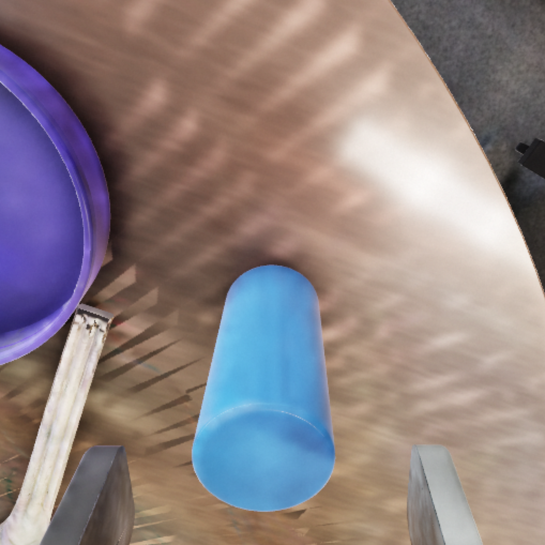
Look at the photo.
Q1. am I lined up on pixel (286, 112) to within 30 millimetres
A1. No

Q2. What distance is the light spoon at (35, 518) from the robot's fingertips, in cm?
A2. 13.7 centimetres from the fingertips.

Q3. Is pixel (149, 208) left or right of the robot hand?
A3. My answer: left.

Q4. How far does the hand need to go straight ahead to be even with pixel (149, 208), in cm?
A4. Still 5.9 centimetres.

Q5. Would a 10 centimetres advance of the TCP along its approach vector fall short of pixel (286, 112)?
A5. No

